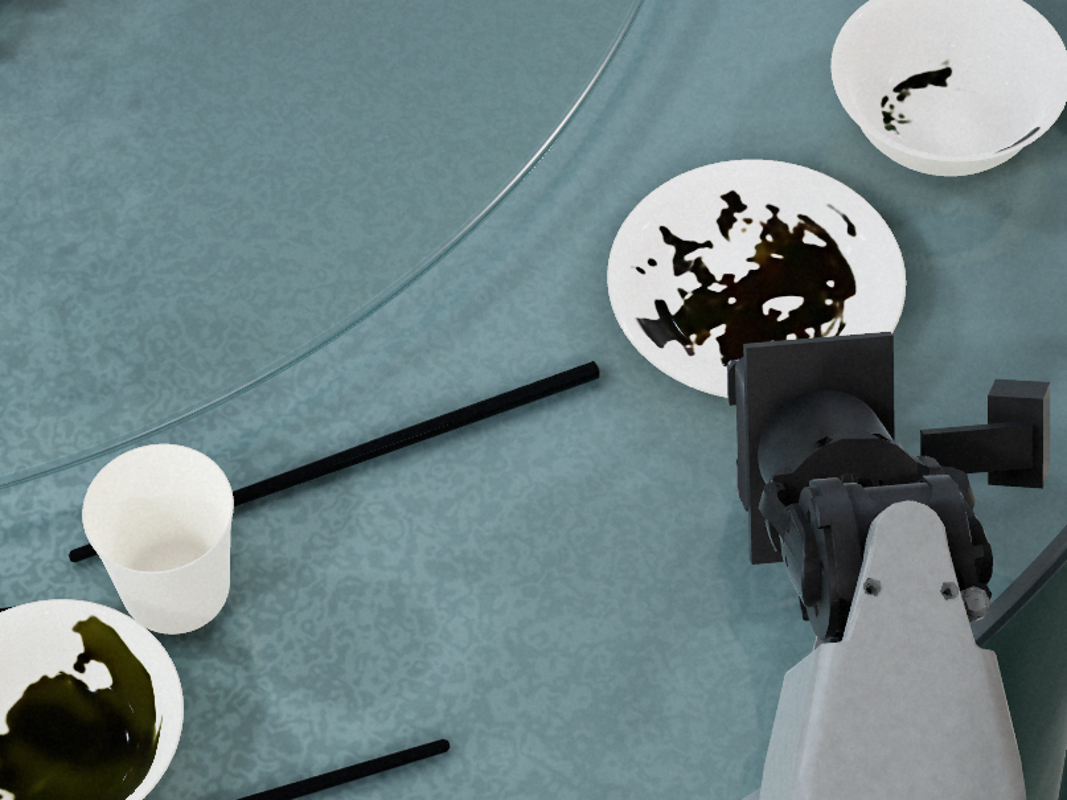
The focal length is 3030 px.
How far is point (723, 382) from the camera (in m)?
1.430
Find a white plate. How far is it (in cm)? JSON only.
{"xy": [741, 277], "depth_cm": 148.3}
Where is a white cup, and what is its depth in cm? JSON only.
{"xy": [167, 541], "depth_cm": 141.0}
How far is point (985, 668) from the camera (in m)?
1.162
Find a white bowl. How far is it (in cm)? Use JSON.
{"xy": [73, 750], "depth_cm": 134.9}
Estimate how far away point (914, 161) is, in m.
1.487
